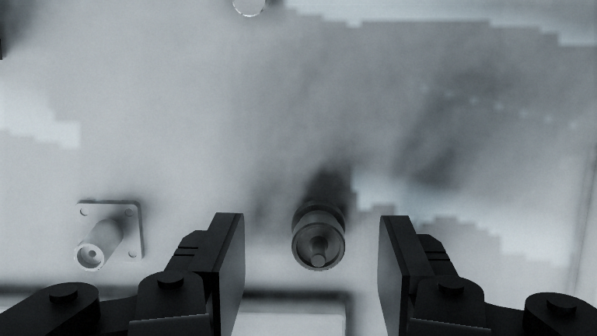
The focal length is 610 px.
the dark grey flanged cylinder seen at (316,229) range from camera: 15.3 cm
range to the spot at pixel (319,54): 15.3 cm
farther object (the spot at pixel (445,295) | the spot at pixel (484,155)): the spot at pixel (484,155)
